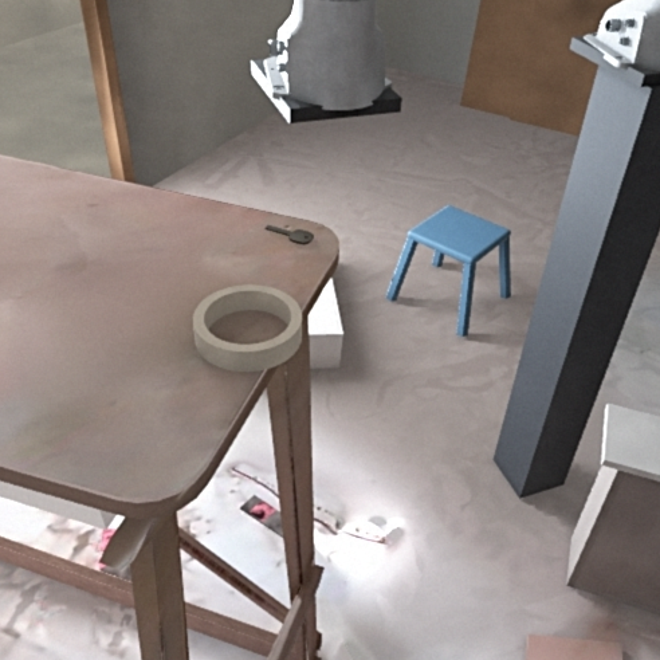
1. The blue stool at (478, 232) further away than the wooden workbench at (79, 358)?
Yep.
2. The cream masking tape roll at (216, 352) is less than 1.2 meters from camera, true?
Yep.
3. At what distance from the camera does pixel (659, 476) appear? Give it in metres.
Roughly 1.327 meters.
4. depth of pixel (134, 498)
Give it in metres.
Roughly 0.478 meters.
5. What's the distance to pixel (305, 285) from the camera position? Give it in metres.
Roughly 0.675 meters.
